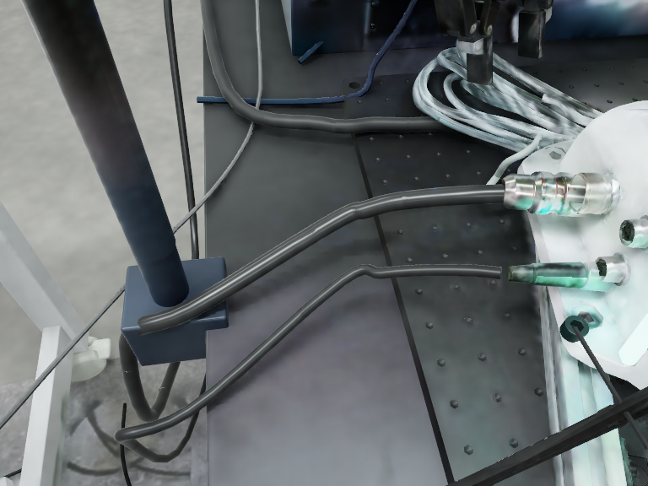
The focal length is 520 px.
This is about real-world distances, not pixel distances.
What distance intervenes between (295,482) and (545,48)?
1.642 ft

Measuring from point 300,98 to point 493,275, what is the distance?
28.3 cm

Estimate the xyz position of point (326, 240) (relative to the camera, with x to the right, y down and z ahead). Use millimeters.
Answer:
(2, -2, 380)

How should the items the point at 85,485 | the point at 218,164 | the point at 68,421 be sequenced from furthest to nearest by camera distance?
the point at 68,421 > the point at 85,485 > the point at 218,164

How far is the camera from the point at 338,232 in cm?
38.5

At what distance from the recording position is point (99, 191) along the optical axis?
1414 mm

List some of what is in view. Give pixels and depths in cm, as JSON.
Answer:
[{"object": "looped grey cables", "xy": [558, 110], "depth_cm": 42.1}, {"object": "cable", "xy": [369, 207], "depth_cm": 32.4}]

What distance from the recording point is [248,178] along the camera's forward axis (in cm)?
41.8

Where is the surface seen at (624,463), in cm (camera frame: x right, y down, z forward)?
(14.7, 10.8, 25.2)

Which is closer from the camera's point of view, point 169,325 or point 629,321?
point 629,321

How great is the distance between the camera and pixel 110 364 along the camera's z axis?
1103mm

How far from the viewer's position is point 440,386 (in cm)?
29.9

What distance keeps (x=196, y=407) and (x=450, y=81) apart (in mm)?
343

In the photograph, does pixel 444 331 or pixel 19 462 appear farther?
pixel 19 462

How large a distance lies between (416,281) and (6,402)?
1.04m

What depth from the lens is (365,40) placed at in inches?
20.67

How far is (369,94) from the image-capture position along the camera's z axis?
471 mm

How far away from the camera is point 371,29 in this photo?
517 millimetres
